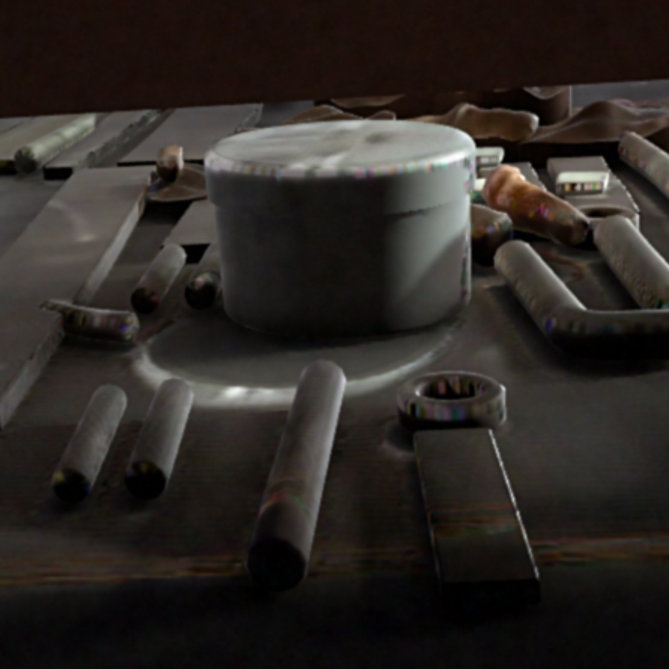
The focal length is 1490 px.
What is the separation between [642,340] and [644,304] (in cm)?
2.3

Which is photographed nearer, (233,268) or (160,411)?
(160,411)

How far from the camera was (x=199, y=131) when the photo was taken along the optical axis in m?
0.490

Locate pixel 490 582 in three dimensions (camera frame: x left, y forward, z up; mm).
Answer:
(-19, 183, -30)

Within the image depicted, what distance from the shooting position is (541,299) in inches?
11.01

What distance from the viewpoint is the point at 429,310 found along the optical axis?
0.954 ft

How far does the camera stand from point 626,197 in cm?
37.1

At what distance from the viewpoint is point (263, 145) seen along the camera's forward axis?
11.77 inches

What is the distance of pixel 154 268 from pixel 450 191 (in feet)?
0.237

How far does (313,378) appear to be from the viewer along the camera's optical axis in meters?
0.244

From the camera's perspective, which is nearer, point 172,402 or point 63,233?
point 172,402

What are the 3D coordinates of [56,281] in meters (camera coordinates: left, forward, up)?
(0.060, 0.319, 0.011)

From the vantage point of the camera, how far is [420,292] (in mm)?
288

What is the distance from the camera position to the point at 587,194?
0.377m

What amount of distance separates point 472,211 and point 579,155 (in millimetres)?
105

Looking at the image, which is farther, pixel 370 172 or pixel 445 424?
pixel 370 172

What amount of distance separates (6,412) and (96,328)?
0.042 meters

